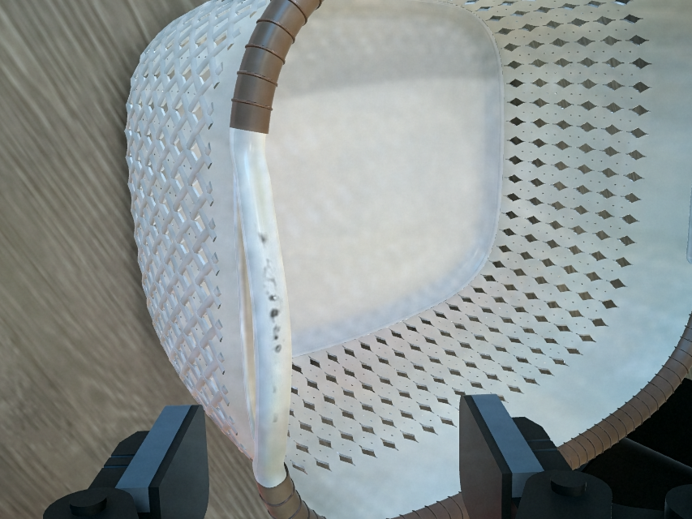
The point at (383, 271) closer than the point at (49, 478)? Answer yes or no.
Answer: No.
In three-dimensional space, how far apart are the point at (2, 454) and the point at (153, 451), in m? Number only.
Answer: 0.261
what depth is the point at (2, 454) at
Report lengths in m. Number only.
Answer: 0.352
Is the separation between the point at (660, 87) and the camera under 0.31 m? Answer yes or no.
Answer: No.
What's the distance from my viewpoint to the point at (510, 106), in m? Number only.
Answer: 0.479
Report the depth value at the point at (153, 451). Report lengths in m. Number only.
Answer: 0.129
the depth at the point at (565, 467), in m? Number only.
Answer: 0.127
